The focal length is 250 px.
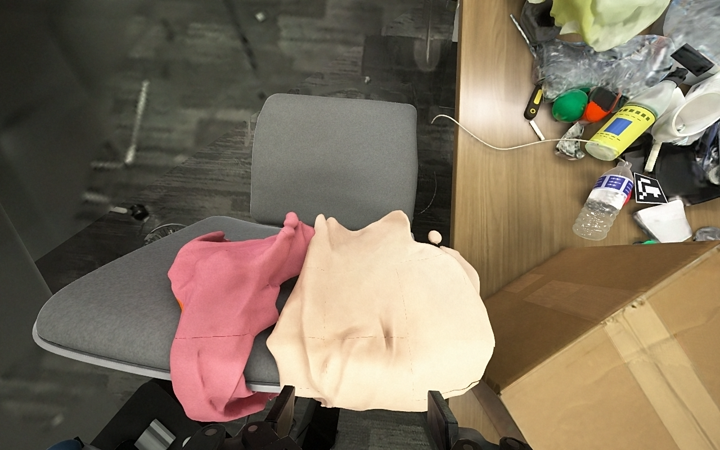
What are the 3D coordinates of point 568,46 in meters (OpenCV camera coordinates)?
(0.499, -0.425, 0.604)

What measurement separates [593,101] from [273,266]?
750 millimetres

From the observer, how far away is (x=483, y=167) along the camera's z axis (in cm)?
60.2

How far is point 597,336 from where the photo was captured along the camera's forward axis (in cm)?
30.7

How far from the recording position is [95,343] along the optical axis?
9.26 inches

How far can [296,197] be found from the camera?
76.4 centimetres

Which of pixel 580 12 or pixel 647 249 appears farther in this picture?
pixel 580 12

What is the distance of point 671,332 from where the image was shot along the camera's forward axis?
1.007 feet

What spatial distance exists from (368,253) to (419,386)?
137 millimetres

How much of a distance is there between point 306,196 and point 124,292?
1.734ft

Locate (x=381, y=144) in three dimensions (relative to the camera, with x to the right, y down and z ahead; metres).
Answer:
(0.065, -0.242, 0.756)

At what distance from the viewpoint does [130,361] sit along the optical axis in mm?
236

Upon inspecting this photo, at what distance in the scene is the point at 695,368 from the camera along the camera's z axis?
30.2cm

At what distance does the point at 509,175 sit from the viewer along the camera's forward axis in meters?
0.599

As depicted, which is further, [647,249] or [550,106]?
[550,106]

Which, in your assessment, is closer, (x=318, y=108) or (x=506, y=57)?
(x=506, y=57)

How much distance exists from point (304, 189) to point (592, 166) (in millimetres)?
739
